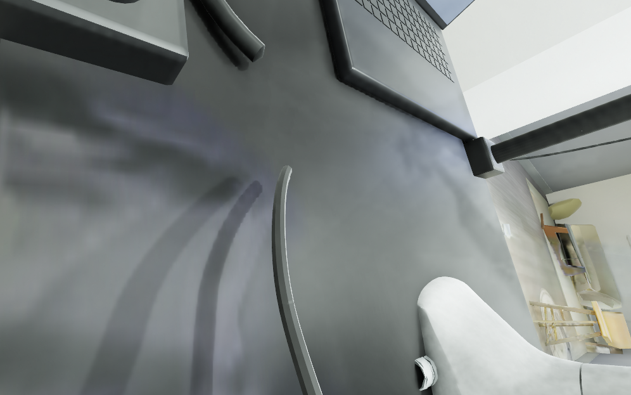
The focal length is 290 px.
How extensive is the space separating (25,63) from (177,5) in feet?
0.221

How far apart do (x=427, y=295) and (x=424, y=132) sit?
22.0 cm

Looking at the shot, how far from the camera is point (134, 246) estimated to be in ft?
0.389

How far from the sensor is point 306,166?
20.5 centimetres

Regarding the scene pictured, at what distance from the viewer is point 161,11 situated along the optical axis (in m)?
0.131

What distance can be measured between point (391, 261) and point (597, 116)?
38.6cm

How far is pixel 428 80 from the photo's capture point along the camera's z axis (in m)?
0.403

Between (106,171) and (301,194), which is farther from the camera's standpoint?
(301,194)

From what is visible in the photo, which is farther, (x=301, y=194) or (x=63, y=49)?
(x=301, y=194)

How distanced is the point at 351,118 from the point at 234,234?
167 mm

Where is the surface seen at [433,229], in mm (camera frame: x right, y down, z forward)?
(129, 35, 315)

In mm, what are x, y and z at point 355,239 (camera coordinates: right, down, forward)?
(30, 32, 218)

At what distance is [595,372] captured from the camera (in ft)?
0.663

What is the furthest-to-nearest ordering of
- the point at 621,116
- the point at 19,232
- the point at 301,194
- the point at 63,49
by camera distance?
the point at 621,116, the point at 301,194, the point at 63,49, the point at 19,232

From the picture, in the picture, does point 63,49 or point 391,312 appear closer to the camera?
point 63,49

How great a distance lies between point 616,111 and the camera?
377 mm

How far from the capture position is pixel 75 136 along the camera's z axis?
0.379ft

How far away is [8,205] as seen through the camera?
3.82 inches

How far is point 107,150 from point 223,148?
0.181ft

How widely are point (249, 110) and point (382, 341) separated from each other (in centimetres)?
18.4

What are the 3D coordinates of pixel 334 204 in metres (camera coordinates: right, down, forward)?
(0.015, 0.005, 0.214)

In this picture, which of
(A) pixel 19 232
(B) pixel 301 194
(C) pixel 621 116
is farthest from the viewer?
(C) pixel 621 116

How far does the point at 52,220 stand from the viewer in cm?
10.3
